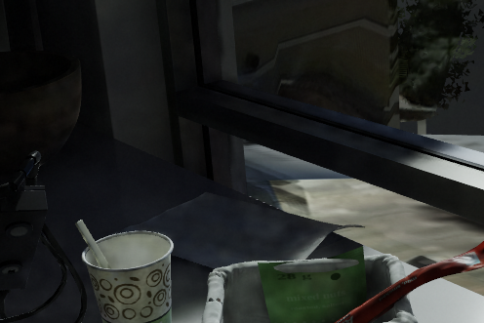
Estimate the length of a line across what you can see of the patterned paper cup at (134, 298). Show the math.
Real span ~ 7.2 cm
Endpoints: (96, 298), (170, 298)
Span in pixels = 170 - 96 = 74 px
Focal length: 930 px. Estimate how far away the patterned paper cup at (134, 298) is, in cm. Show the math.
Distance from the camera = focal length * real span / span in pixels = 930 * 7.2 / 74 = 90.5 cm
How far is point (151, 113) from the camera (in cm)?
166.2
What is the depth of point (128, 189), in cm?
137.7
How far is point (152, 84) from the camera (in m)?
1.647
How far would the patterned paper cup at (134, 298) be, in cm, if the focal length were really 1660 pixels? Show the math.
Distance from the camera = focal length * real span / span in pixels = 1660 * 7.2 / 74 = 161.5 cm
